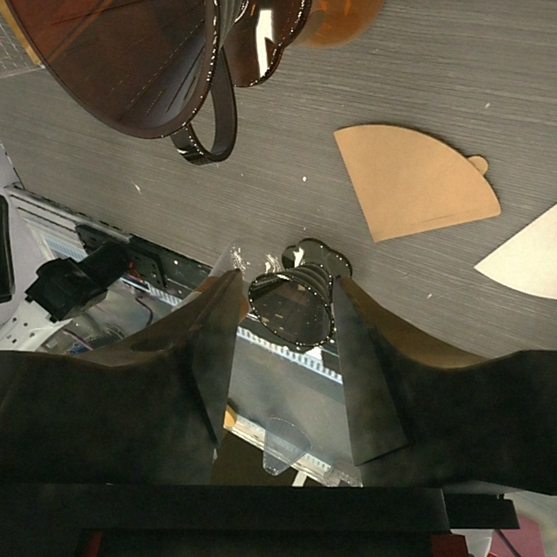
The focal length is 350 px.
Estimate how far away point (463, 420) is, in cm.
4.7
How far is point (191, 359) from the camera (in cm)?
7.9
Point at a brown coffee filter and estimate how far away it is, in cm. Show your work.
Pixel: (405, 190)
Opposite edges: (353, 186), (482, 158)
Apparent size = √((482 − 353)² + (186 − 158)²) = 132 px
True size ≈ 11.1 cm
Depth = focal length × true size ÷ apparent size = 350 × 11.1 ÷ 132 = 29.4 cm
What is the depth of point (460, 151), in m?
0.286
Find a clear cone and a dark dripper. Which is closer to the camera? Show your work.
Clear cone: pixel (281, 439), depth ≈ 73.6 cm
Dark dripper: pixel (312, 322), depth ≈ 41.5 cm
Compare the depths: 41.5 < 73.6
Closer: dark dripper
